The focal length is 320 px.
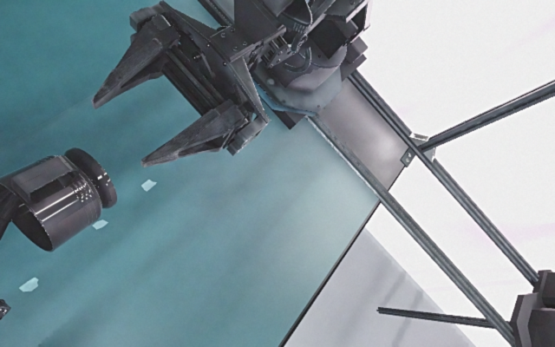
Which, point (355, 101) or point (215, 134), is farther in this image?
point (355, 101)

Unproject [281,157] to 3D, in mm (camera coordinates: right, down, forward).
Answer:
(7, -30, 595)

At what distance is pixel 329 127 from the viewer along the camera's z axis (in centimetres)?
64.3

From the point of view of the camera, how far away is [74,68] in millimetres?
491

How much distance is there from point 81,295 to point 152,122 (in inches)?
10.39

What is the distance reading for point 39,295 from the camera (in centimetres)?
39.7

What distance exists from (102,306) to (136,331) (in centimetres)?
5.5

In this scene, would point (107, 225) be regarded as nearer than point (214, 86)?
No

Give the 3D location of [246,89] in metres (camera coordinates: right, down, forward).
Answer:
(-0.028, -0.077, 0.295)

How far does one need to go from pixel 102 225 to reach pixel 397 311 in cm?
124.6

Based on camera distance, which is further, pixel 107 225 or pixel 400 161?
pixel 400 161

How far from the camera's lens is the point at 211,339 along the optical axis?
0.460 meters

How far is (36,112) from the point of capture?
454mm

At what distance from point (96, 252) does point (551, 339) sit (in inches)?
33.76

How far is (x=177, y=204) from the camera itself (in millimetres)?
495

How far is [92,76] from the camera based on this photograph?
0.499 meters

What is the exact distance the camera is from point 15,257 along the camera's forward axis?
0.398m
